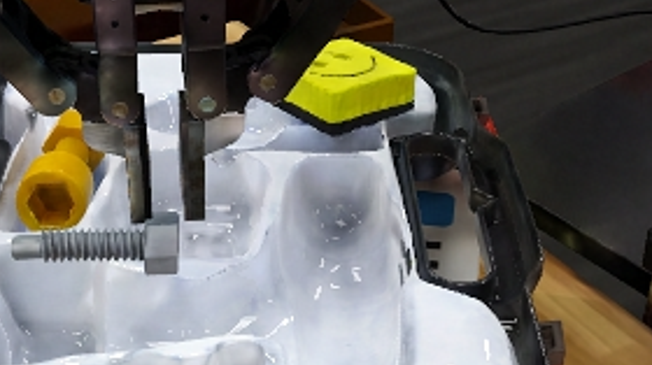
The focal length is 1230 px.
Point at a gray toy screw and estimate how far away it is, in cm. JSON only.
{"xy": [159, 233], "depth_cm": 38.2}
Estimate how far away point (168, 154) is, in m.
0.531
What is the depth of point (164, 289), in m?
0.449
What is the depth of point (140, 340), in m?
0.454
